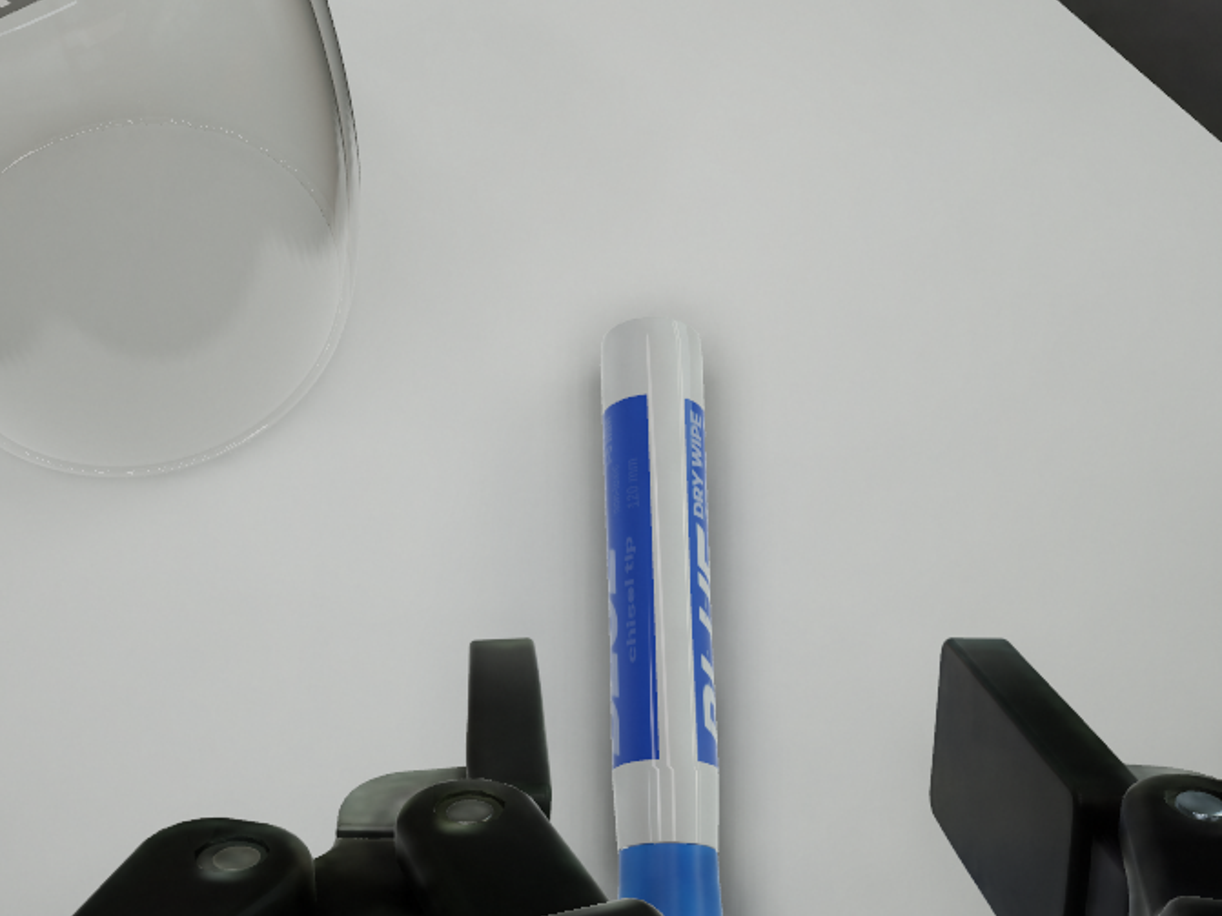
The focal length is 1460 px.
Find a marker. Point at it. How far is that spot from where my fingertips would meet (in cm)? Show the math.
Where the fingertips would meet: at (729, 709), depth ≈ 16.8 cm
Marker: at (652, 448), depth ≈ 25.1 cm
Forward = object depth − fingertip depth = 25.1 − 16.8 = 8.3 cm
Right of the fingertips ≈ -0.1 cm
Down from the fingertips ≈ -3.0 cm
Distance = √(forward² + right² + down²) = √(8.3² + (-0.1)² + (-3.0)²) = 8.8 cm
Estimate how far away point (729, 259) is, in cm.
29.1
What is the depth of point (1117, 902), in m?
0.12
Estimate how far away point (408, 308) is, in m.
0.28
